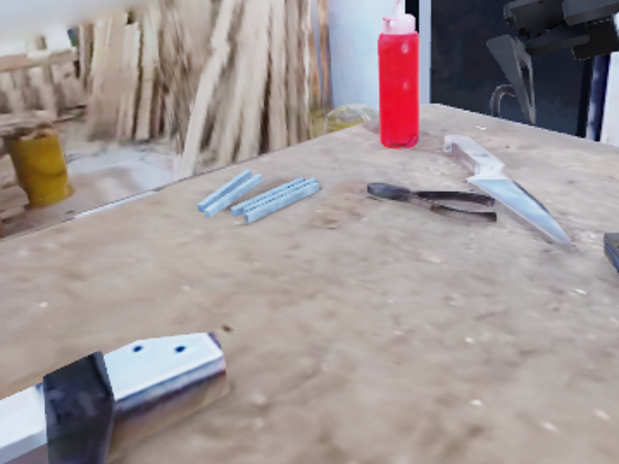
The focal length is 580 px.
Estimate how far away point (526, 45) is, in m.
0.530
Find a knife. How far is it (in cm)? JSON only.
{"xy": [528, 207], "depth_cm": 62.1}
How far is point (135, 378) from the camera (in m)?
0.391
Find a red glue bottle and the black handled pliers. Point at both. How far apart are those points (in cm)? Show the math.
Red glue bottle: pixel (393, 56), depth ≈ 77.8 cm
Black handled pliers: pixel (393, 192), depth ≈ 67.6 cm
Difference across the image ≈ 17.8 cm
Depth difference = 77.8 - 67.6 = 10.2 cm
Straight-line distance = sqrt(difference across the image^2 + depth difference^2) = sqrt(17.8^2 + 10.2^2) = 20.5 cm
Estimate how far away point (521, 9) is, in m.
0.499
